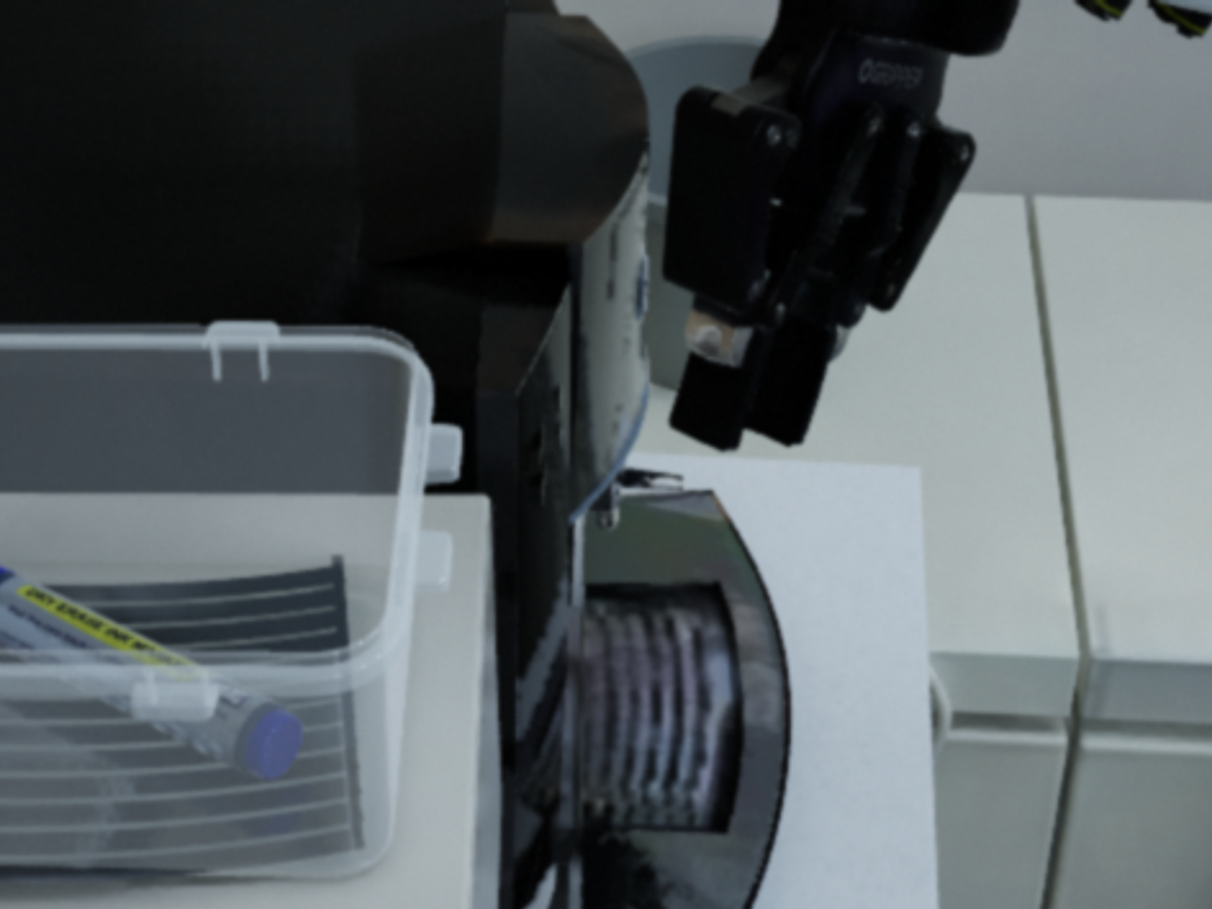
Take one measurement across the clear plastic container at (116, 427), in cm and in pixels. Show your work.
Real span ≈ 13.5 cm
Edges: (72, 867), (83, 326)
Span in the image = √((83 − 72)² + (867 − 326)²) = 541 px
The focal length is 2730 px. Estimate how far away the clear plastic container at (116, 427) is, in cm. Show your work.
Distance = focal length × real span / span in the image = 2730 × 13.5 / 541 = 68.1 cm
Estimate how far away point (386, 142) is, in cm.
99.3
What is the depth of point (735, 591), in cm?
122.2
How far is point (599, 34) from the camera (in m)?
1.02
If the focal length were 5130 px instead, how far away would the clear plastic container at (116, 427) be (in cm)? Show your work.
Distance = focal length × real span / span in the image = 5130 × 13.5 / 541 = 128.0 cm
